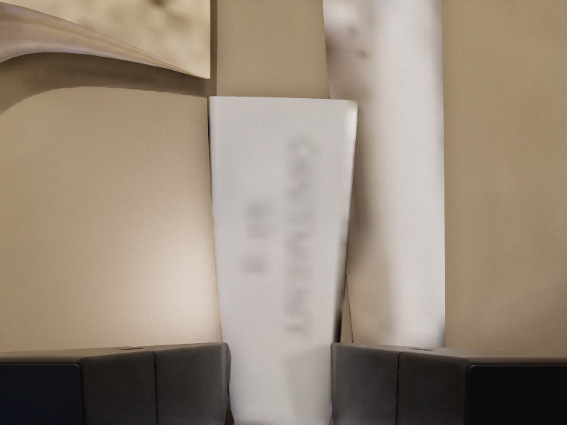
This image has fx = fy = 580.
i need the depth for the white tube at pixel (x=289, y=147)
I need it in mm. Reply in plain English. The white tube at pixel (x=289, y=147) lies at roughly 137 millimeters from the camera.
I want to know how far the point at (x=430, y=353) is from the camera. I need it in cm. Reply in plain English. The point at (x=430, y=353) has a depth from the camera of 6.7 centimeters.
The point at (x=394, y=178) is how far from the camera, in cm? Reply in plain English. From the lens, the point at (x=394, y=178) is about 14.1 centimeters away.
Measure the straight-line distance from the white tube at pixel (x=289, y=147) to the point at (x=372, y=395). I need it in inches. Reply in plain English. The vector from the white tube at pixel (x=289, y=147) to the point at (x=372, y=395) has a length of 2.6 inches.
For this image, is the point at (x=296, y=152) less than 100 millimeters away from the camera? no
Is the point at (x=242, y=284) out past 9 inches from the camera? no
